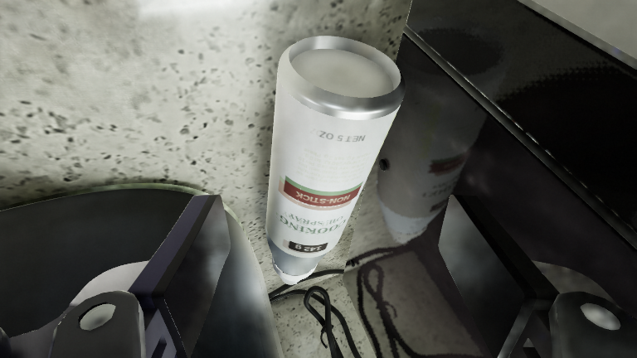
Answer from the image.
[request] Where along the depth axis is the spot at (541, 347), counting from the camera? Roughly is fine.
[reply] approximately 6 centimetres
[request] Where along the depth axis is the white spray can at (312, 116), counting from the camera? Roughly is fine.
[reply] approximately 11 centimetres
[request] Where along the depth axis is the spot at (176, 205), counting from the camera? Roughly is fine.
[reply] approximately 16 centimetres
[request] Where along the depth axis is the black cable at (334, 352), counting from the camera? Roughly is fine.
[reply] approximately 32 centimetres
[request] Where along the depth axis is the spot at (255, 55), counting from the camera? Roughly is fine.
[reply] approximately 13 centimetres
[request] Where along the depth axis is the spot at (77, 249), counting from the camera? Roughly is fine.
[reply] approximately 13 centimetres
